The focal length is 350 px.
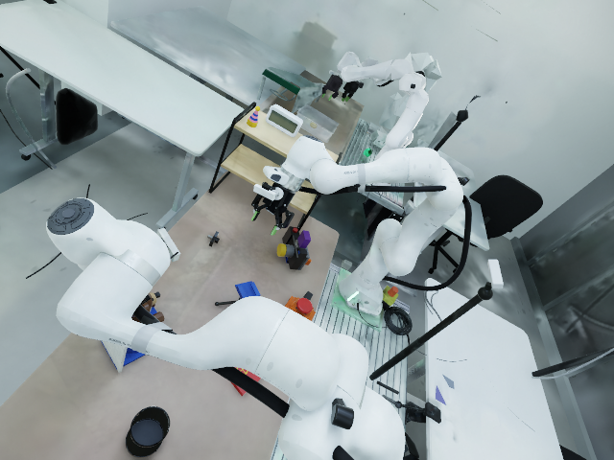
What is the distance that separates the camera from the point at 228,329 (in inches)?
19.65

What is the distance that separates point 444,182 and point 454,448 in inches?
36.27

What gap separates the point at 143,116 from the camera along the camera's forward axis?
5.342 feet

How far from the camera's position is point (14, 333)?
156.4 cm

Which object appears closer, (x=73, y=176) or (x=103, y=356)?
(x=103, y=356)

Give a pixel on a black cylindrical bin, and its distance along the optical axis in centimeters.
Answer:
[138, 436], 80.4 centimeters

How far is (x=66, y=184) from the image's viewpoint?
2202mm

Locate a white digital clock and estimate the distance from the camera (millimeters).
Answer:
[279,120], 1328 millimeters

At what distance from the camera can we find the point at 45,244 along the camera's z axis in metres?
1.89

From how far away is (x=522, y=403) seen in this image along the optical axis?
1.51m

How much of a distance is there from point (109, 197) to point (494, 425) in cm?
242.1

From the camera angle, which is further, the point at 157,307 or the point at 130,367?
the point at 157,307

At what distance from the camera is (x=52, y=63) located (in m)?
1.60

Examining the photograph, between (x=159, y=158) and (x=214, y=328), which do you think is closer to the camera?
(x=214, y=328)

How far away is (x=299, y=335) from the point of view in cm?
50.5

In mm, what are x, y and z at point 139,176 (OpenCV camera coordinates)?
(-1205, -383, 2511)

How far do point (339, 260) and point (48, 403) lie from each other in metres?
2.24

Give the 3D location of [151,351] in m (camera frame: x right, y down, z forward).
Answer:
(-0.222, 0.173, 0.497)

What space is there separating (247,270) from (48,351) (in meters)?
1.08
